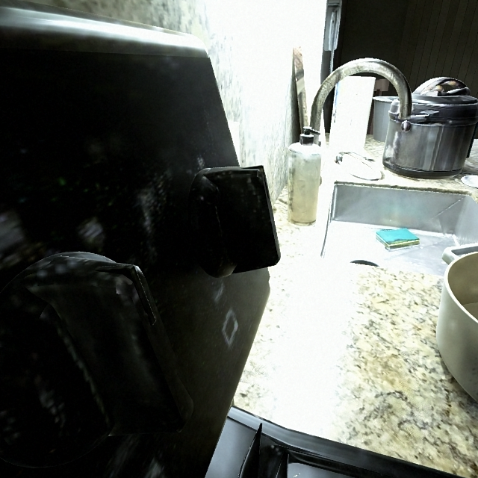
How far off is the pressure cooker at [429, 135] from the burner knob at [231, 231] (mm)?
1093 mm

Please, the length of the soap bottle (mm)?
214 mm

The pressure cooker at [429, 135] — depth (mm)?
1007 mm

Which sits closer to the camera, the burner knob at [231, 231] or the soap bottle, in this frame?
the burner knob

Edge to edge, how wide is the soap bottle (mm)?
69 mm

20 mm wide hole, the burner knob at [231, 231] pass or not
no

